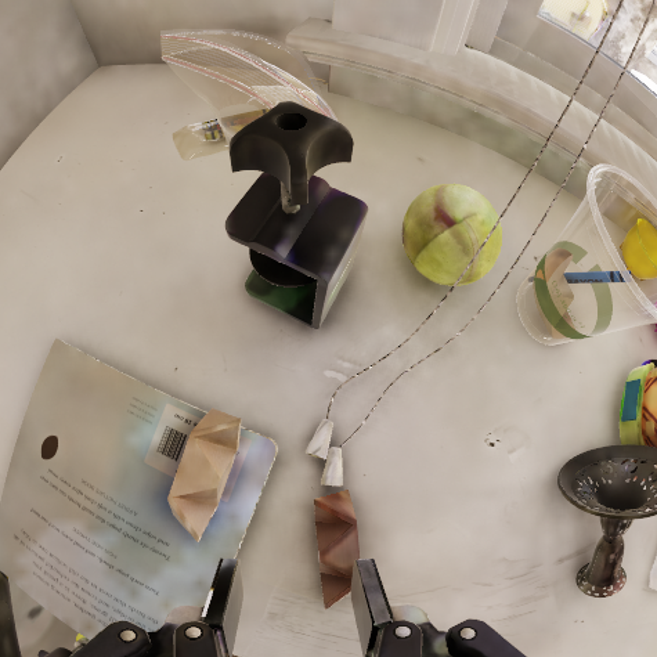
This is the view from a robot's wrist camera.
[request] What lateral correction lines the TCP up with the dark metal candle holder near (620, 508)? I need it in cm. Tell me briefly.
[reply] About 21 centimeters right.
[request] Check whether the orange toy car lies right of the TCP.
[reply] Yes.
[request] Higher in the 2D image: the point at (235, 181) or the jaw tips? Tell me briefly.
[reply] In the 2D image, the point at (235, 181) appears higher than the jaw tips.
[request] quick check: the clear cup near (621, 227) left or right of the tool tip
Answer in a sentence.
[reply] For the clear cup near (621, 227), it's right.
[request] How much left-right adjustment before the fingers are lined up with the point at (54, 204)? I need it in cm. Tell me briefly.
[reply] Close to 22 centimeters left.
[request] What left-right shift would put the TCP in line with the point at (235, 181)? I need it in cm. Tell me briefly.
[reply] Roughly 5 centimeters left for the point at (235, 181).
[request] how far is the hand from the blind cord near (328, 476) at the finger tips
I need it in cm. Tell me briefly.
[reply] 6 centimeters from the fingertips.
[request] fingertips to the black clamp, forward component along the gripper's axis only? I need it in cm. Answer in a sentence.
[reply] I'd say 3 centimeters.
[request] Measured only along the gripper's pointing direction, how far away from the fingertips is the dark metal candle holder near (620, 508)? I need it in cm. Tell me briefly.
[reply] 2 centimeters forward.
